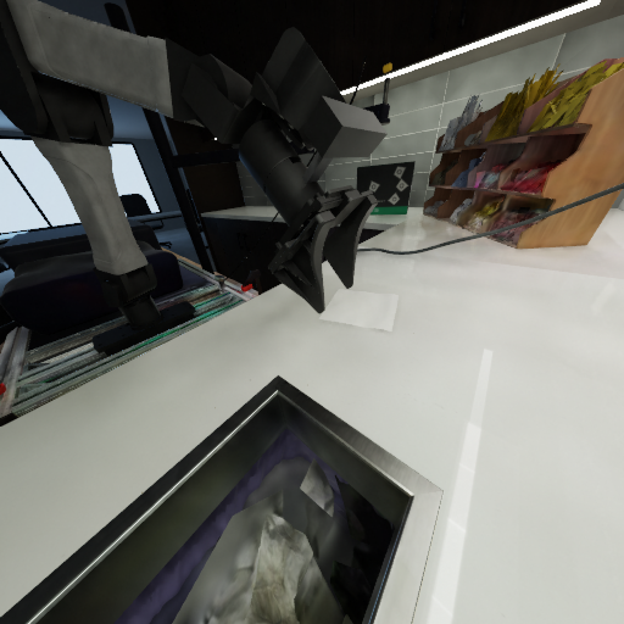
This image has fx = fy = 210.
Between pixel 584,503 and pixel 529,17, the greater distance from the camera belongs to pixel 529,17.
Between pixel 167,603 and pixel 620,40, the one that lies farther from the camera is pixel 620,40.
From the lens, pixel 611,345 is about 26.6 cm away.
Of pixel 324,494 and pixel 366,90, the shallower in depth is pixel 324,494.
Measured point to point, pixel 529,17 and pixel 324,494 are 149.5 cm apart.
